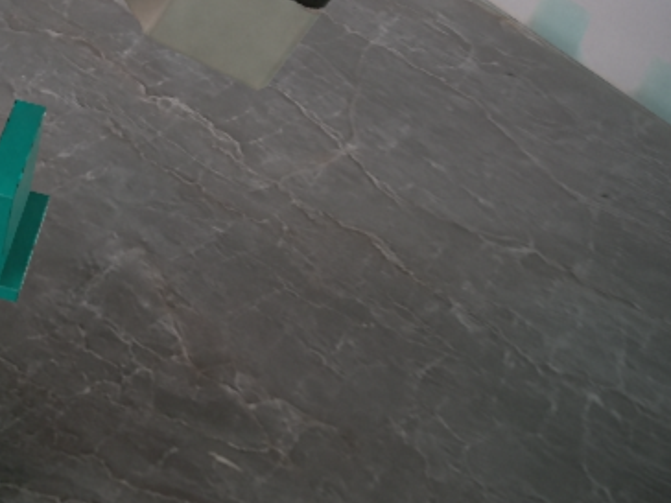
How much is the distance from the spot at pixel (596, 303) to the spot at pixel (109, 290)?
A) 16 cm
B) 8 cm
A)
Which one's further back, the spot at pixel (657, 157) or the spot at pixel (105, 137)?
A) the spot at pixel (105, 137)
B) the spot at pixel (657, 157)
B)
Compute the depth of the spot at pixel (596, 303) in camera coordinates.
A) 11 cm
B) 44 cm
C) 87 cm
D) 22 cm
B)
Could you check which is nearer to the camera, the spot at pixel (23, 498) or the spot at pixel (295, 295)?
A) the spot at pixel (23, 498)
B) the spot at pixel (295, 295)
A)
Please compute the straight-line distance between the spot at pixel (105, 137) and the spot at pixel (295, 295).
A) 6 cm
B) 9 cm
C) 4 cm
B)
For this image, is the camera closer to the spot at pixel (109, 290) or not, when compared with the spot at pixel (629, 157)?
A) No
B) Yes
B)
Distance, the spot at pixel (23, 498) to the spot at pixel (657, 157)?
A) 21 cm
B) 30 cm
B)
